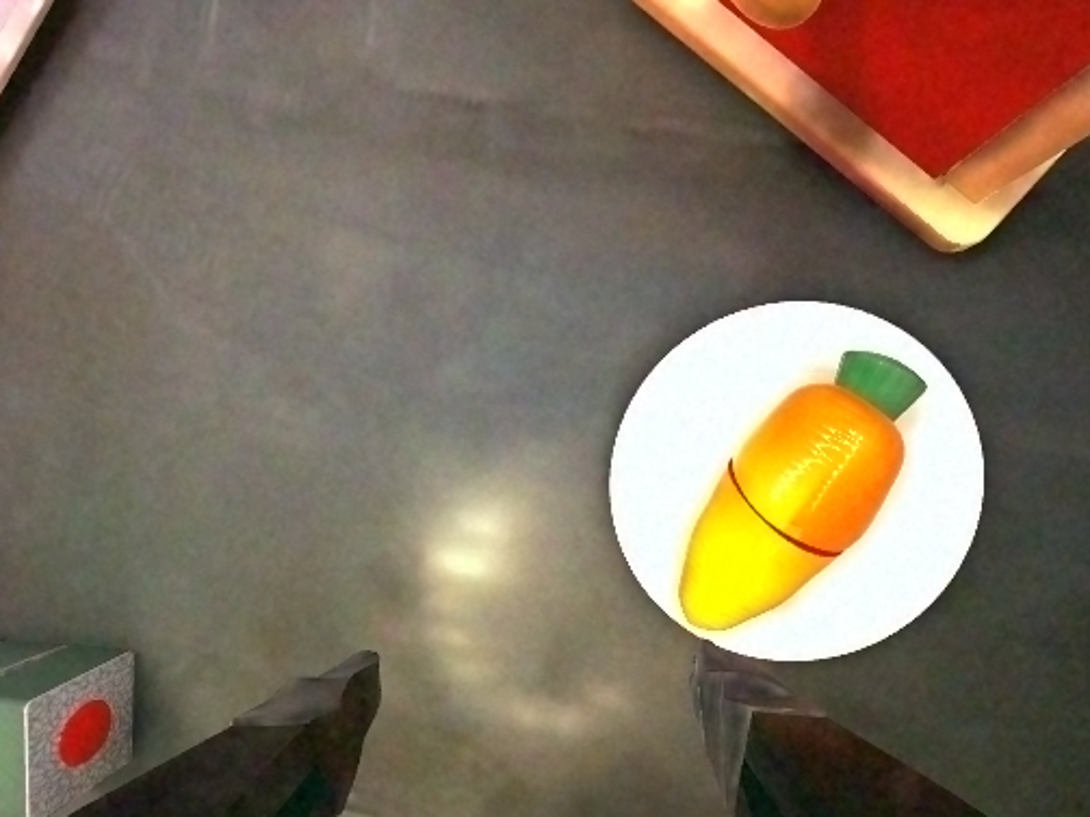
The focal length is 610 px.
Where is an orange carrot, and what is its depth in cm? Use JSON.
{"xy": [800, 467], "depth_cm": 14.1}
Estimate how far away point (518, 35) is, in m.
0.176
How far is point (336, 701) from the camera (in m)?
0.105
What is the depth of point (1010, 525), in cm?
17.3
